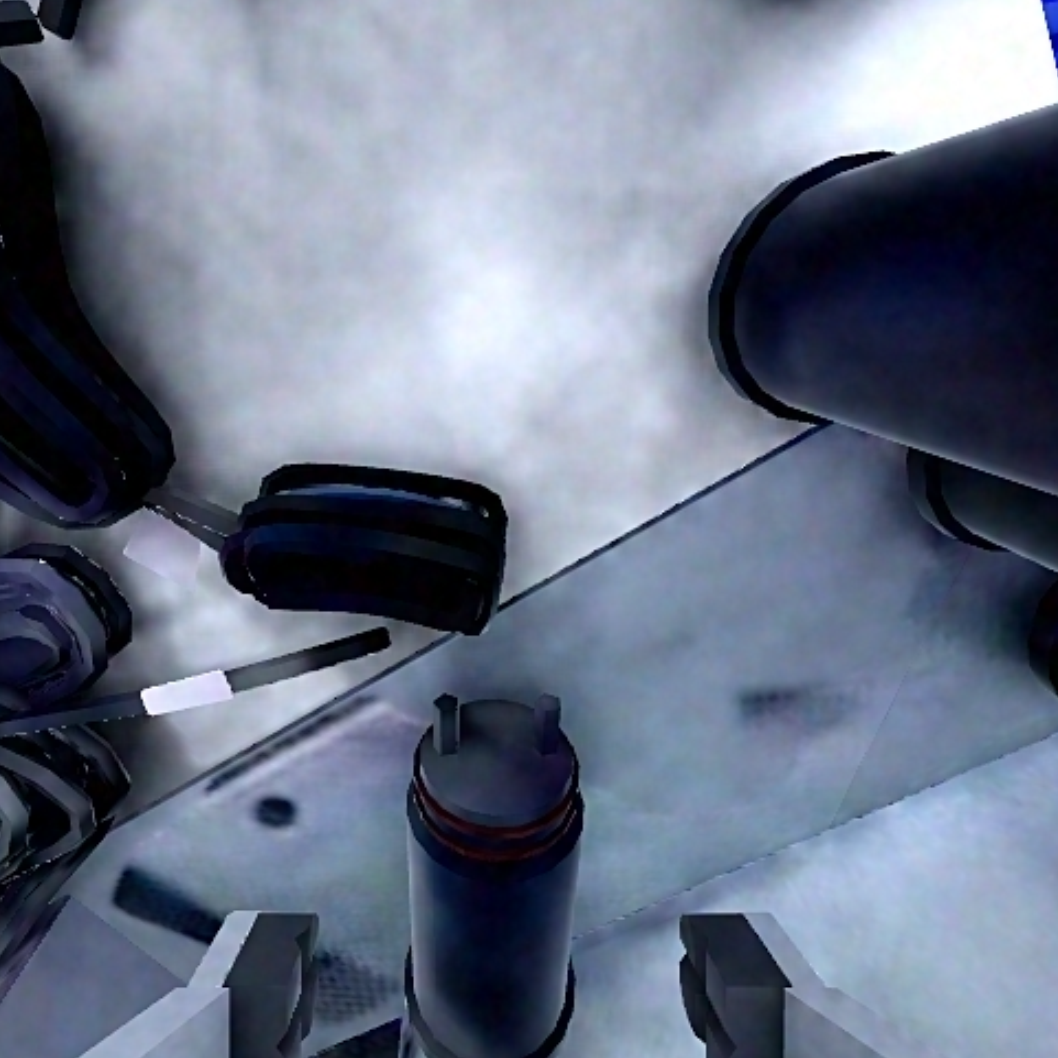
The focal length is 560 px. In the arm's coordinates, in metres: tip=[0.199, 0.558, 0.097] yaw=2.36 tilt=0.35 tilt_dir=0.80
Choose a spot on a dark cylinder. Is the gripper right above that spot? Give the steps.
Dark cylinder: at (515, 971)
Spot straight below the gripper: (494, 865)
Gap right in the image ≈ 0.006 m
Gap up in the image ≈ -0.028 m
Image right, in the arm's axes = (cos(yaw), sin(yaw)) = (cos(2.36), sin(2.36)) = (-0.710, 0.704)
Image up, in the arm's axes = (-sin(yaw), cos(yaw)) = (-0.704, -0.710)
Move = gap right * image right + gap up * image up = 0.006 * (-0.710, 0.704) + (-0.028) * (-0.704, -0.710) = (0.015, 0.024) m
New position = tip + move = (0.199, 0.558) + (0.015, 0.024) = (0.214, 0.582) m
Distance to move = sqrt(0.015^2 + 0.024^2) = 0.028 m
Lined up (within 0.02 m)? 0.028 >= 0.02, so no
